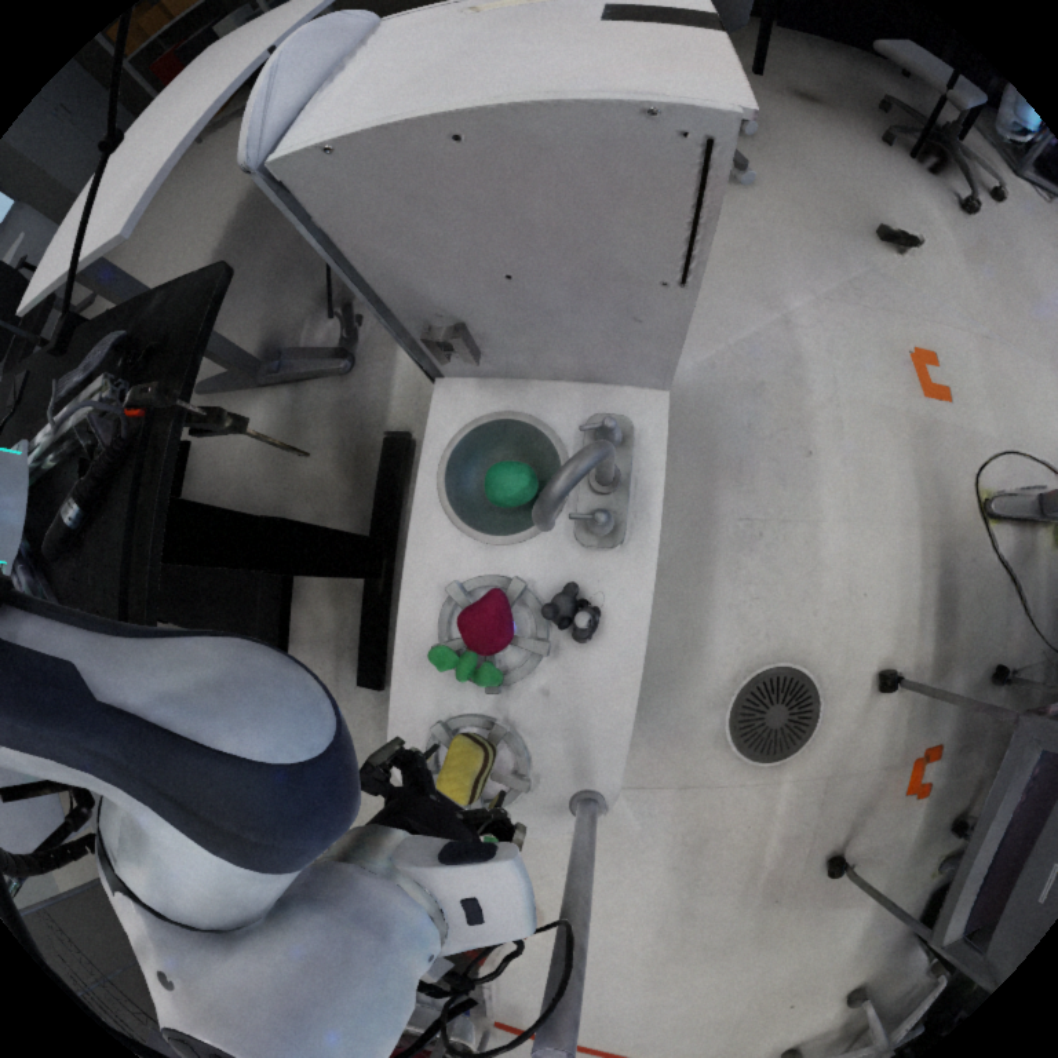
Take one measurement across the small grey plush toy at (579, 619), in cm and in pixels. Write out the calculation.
Actual size ≈ 5.9 cm
Opposite edges: (555, 595), (593, 633)
Size in the image = √((593 − 555)² + (633 − 595)²) = 54 px
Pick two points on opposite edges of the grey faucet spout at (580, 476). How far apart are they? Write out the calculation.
Actual size ≈ 9.2 cm
Opposite edges: (531, 516), (615, 450)
Size in the image = √((615 − 531)² + (516 − 450)²) = 107 px
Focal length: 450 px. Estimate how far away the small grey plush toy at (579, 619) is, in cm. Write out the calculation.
Depth = focal length × actual size / size in the image = 450 × 5.9 / 54 = 49.2 cm
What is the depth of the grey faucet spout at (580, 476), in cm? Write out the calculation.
Depth = focal length × actual size / size in the image = 450 × 9.2 / 107 = 38.7 cm
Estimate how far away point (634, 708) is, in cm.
48.1
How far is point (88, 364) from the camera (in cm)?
31.3
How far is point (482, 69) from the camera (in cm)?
17.4
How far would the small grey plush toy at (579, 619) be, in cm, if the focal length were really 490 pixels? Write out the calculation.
Depth = focal length × actual size / size in the image = 490 × 5.9 / 54 = 53.5 cm
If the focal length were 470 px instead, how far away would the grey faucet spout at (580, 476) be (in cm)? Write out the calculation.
Depth = focal length × actual size / size in the image = 470 × 9.2 / 107 = 40.4 cm
